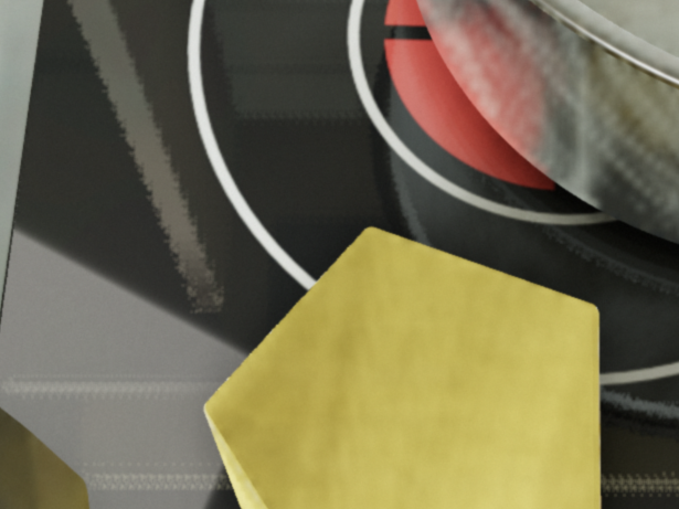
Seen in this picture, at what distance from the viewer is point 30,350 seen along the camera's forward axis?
0.17 m

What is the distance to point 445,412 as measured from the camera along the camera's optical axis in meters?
0.13

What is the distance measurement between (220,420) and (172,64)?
3.09 inches

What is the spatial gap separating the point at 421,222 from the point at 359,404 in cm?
5.7

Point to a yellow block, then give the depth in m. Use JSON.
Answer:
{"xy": [333, 444], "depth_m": 0.127}

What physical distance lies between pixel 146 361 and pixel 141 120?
36 mm

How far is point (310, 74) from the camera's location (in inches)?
7.51

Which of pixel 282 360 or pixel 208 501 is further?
pixel 208 501

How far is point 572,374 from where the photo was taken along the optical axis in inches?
5.08

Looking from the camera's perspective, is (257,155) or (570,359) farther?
(257,155)

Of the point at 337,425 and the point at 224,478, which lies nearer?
the point at 337,425

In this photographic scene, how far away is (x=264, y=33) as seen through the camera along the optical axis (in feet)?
0.64

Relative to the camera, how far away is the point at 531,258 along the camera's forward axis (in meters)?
0.18

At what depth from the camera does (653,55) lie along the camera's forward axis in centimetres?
13.0

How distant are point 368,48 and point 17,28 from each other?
51 mm

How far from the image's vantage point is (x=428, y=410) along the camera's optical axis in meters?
0.13

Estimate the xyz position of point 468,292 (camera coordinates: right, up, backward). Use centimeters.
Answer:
(1.3, -0.4, -13.3)

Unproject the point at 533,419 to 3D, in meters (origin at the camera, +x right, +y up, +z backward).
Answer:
(0.019, -0.016, -0.127)
